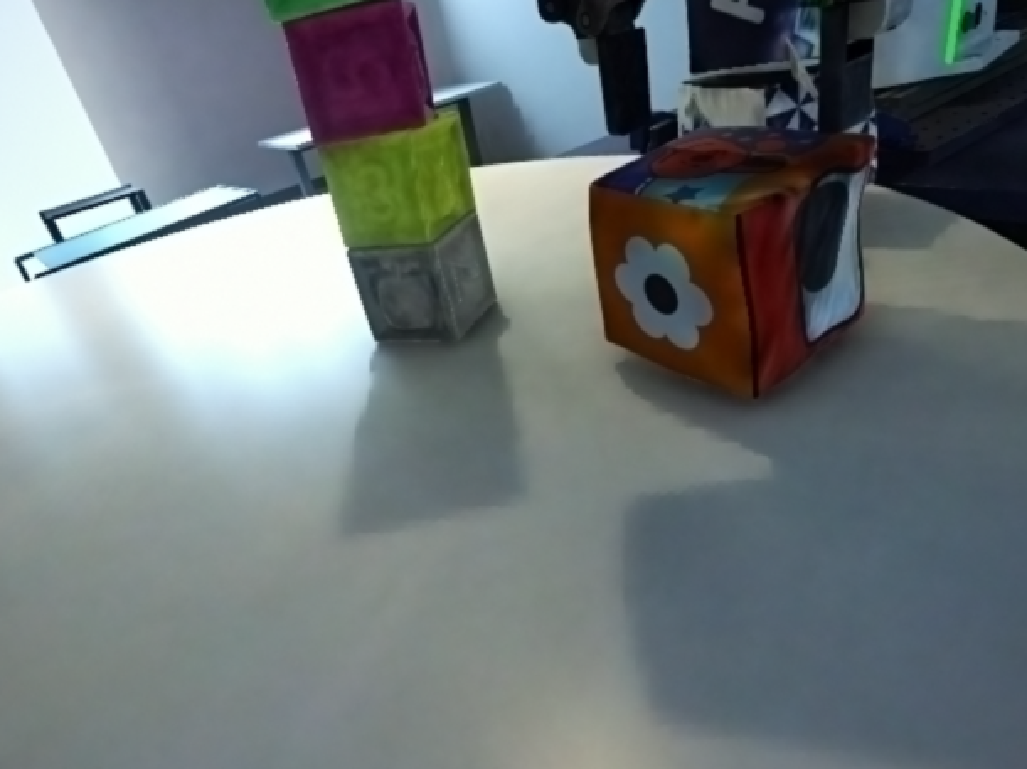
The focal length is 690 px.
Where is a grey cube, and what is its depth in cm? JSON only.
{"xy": [403, 298], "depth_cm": 37.2}
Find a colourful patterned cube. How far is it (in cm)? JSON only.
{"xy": [677, 246], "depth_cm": 24.9}
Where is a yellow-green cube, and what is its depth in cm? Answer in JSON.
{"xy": [428, 190], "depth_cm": 34.8}
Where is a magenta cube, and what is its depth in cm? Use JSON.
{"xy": [342, 79], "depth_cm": 32.1}
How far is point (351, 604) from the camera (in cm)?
22.0
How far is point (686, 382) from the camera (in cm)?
29.1
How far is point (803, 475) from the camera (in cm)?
22.7
